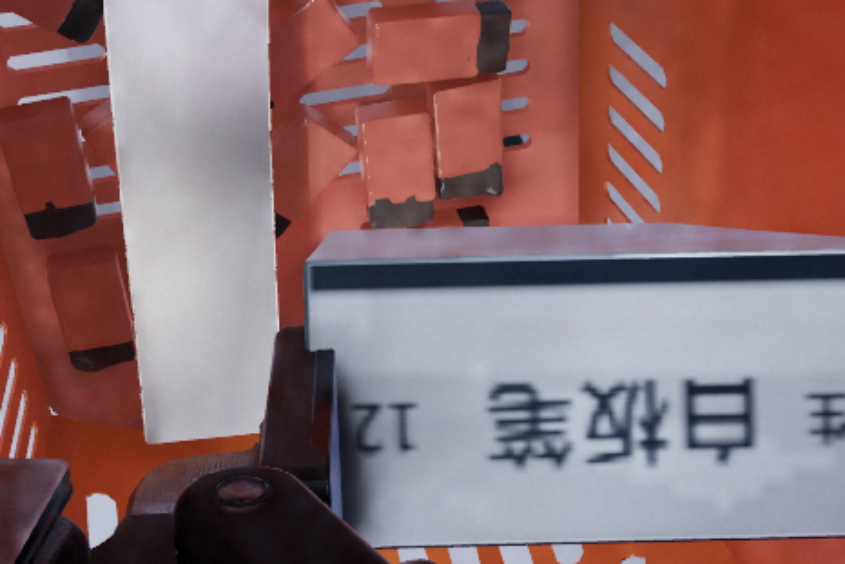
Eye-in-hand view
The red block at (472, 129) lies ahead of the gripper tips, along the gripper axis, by 27.0 centimetres.
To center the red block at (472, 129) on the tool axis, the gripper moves 0.5 centimetres right and 4.2 centimetres down.
